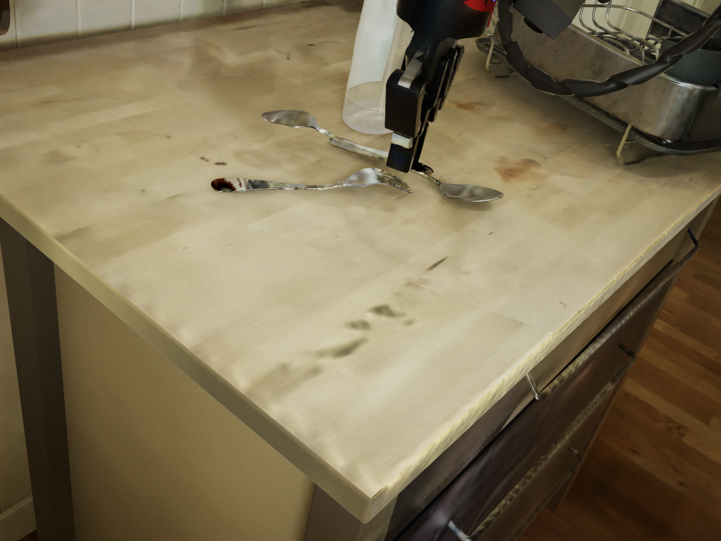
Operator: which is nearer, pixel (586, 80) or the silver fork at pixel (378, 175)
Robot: pixel (586, 80)
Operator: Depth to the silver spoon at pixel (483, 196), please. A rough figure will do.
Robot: roughly 78 centimetres
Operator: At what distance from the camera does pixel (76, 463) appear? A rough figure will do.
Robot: roughly 99 centimetres
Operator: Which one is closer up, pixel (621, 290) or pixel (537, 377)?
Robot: pixel (537, 377)
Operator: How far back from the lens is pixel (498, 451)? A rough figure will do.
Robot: roughly 90 centimetres
